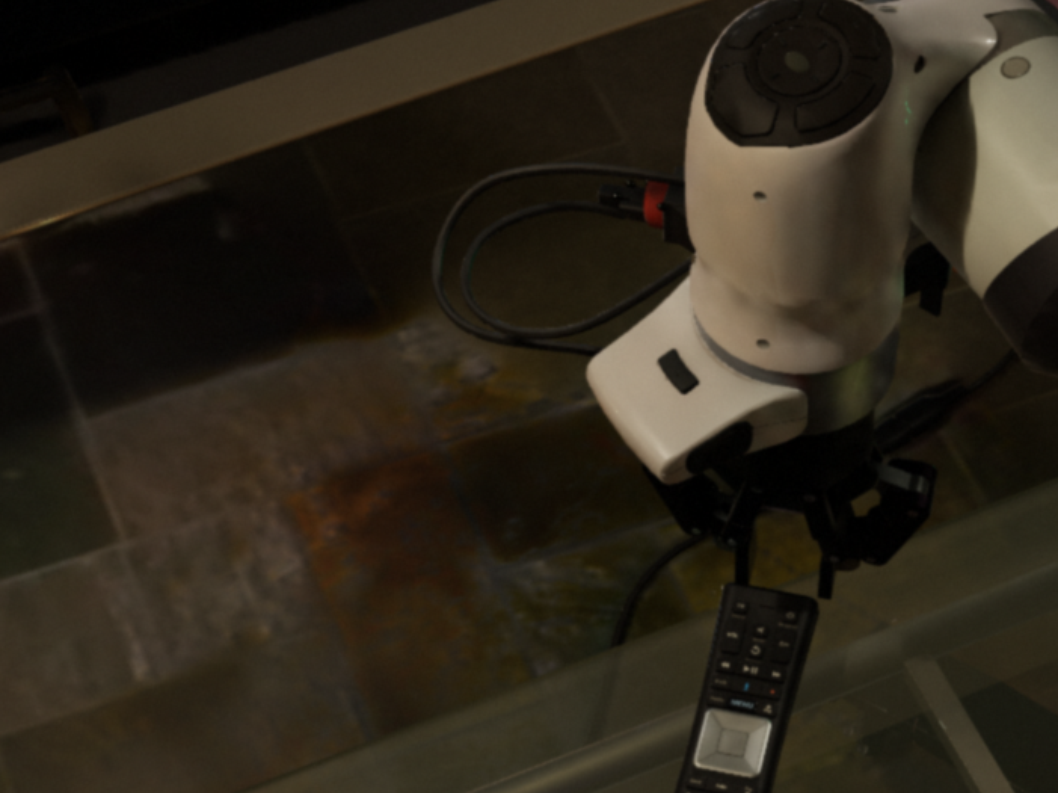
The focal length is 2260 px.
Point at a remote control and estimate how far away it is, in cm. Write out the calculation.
Pixel: (741, 659)
Edges: (687, 746), (777, 768)
Apparent size = √((777 - 687)² + (768 - 746)²) = 93 px
True size ≈ 4.7 cm
Depth = focal length · true size / apparent size = 2260 · 4.7 / 93 = 114.2 cm
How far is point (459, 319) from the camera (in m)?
1.016
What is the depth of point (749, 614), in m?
1.169
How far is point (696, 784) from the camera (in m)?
1.120
